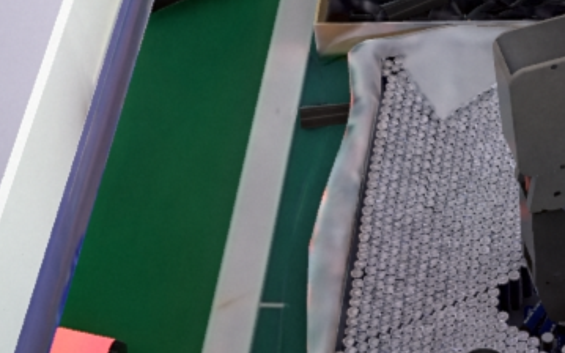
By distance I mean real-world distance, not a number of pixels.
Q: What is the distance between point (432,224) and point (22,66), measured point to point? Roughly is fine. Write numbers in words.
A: Two feet
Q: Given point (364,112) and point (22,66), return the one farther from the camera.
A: Point (364,112)
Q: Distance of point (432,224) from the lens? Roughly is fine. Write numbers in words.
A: Five feet
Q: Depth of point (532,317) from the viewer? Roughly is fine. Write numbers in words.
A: Five feet
